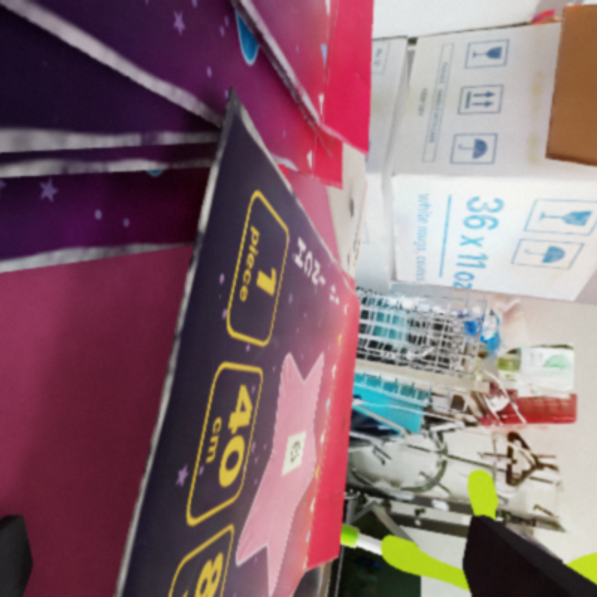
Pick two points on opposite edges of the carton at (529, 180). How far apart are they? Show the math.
Physical size ~ 42.3 cm
Edges: (516, 293), (548, 24)
Size in the image = sqrt((548 - 516)**2 + (293 - 24)**2) = 271 px
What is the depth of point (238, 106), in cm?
9.7
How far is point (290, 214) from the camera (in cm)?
13.8
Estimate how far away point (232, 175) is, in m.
0.097
